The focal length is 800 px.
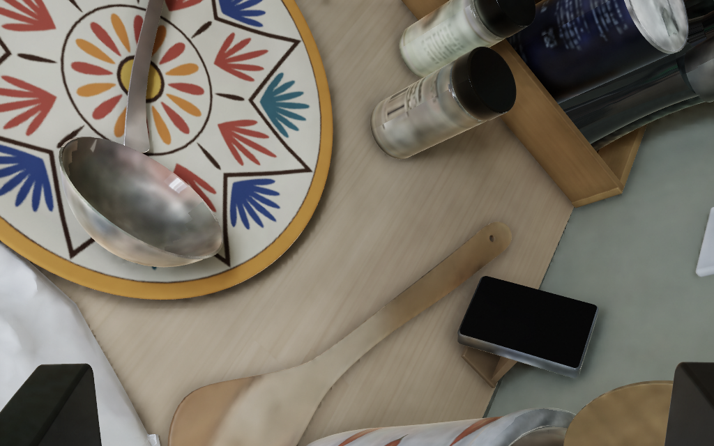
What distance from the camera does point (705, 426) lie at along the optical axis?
102 millimetres

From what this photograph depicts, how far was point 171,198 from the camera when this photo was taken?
46.3 centimetres

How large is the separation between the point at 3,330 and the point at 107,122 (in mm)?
141

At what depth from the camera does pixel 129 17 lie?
0.485 meters

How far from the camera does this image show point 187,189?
0.465 meters

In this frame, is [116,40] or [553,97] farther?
[553,97]

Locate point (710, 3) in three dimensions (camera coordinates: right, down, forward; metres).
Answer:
(0.320, -0.198, 0.722)

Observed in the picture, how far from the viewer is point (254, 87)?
530mm

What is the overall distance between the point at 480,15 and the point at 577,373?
262 mm

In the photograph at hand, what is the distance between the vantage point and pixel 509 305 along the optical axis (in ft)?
1.949

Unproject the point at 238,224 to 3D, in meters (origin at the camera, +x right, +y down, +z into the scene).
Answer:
(-0.073, 0.001, 0.492)

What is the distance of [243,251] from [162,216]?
55 mm

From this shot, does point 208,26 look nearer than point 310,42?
Yes

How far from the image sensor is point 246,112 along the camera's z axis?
522mm

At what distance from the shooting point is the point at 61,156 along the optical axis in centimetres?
39.6

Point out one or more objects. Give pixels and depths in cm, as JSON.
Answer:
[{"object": "wooden spatula", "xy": [270, 421], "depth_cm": 47.9}, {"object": "spice jar", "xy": [417, 116], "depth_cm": 55.7}, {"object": "steel ladle", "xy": [120, 203], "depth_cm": 44.8}, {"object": "small black timer", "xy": [530, 331], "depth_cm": 57.7}]

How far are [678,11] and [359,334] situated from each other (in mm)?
361

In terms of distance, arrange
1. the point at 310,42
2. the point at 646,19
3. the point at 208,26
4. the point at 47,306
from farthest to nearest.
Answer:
the point at 646,19 → the point at 310,42 → the point at 208,26 → the point at 47,306
